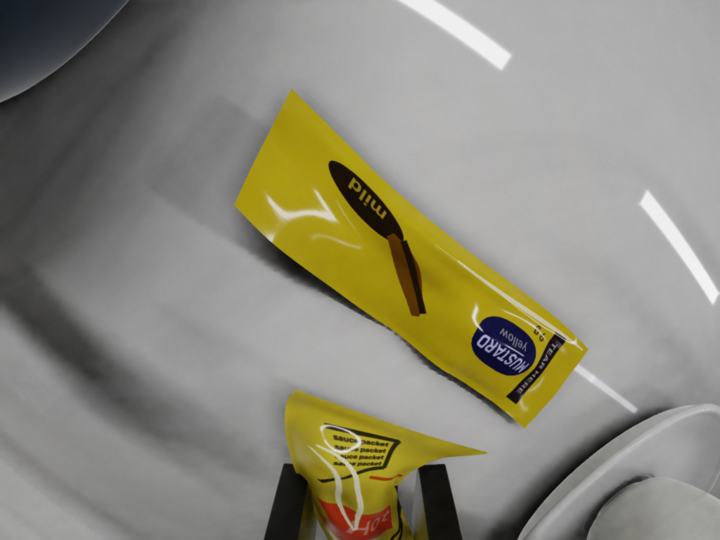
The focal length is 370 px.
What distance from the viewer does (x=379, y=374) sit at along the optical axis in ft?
0.319

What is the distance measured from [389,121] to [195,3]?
0.060m

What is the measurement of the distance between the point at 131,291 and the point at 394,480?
0.271 feet

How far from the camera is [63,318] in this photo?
0.091 meters

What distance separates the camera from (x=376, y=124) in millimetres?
82

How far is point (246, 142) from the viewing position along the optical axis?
0.082 metres

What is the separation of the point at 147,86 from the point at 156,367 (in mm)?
77

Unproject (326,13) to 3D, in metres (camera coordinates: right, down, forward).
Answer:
(-0.008, -0.062, 0.075)

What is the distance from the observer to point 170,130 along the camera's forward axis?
0.080m

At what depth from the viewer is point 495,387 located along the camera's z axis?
0.302 ft

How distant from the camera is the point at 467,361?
88 mm

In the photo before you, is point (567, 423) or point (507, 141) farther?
point (567, 423)

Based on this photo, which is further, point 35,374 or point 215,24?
point 35,374

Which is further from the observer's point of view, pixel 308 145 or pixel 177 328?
pixel 177 328

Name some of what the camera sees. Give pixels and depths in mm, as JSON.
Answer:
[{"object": "yellow packet", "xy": [358, 467], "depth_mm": 66}]

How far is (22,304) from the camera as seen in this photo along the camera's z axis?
0.292 feet

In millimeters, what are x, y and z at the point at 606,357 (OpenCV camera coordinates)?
(79, 28, 100)

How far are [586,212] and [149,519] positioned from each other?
0.190 meters
